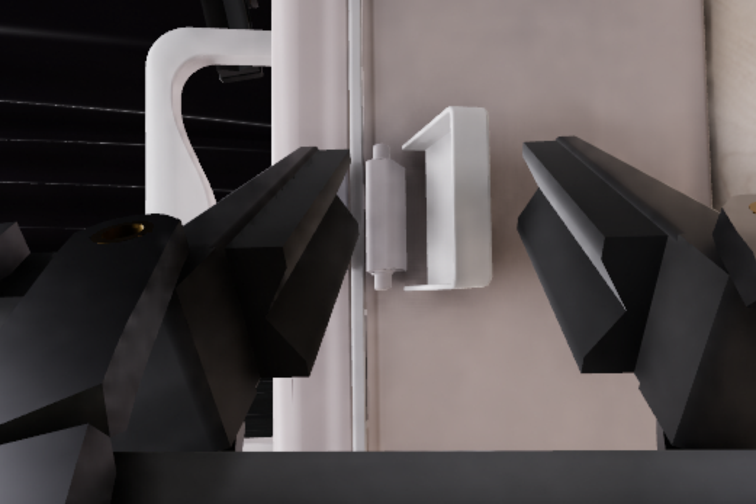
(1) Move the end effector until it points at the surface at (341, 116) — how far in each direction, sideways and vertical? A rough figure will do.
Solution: Left 3 centimeters and up 1 centimeter.
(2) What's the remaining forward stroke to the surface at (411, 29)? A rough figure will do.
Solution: About 6 centimeters.
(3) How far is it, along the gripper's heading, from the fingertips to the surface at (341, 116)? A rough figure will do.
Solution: About 4 centimeters.
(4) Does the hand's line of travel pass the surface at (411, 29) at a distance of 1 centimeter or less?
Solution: Nope.
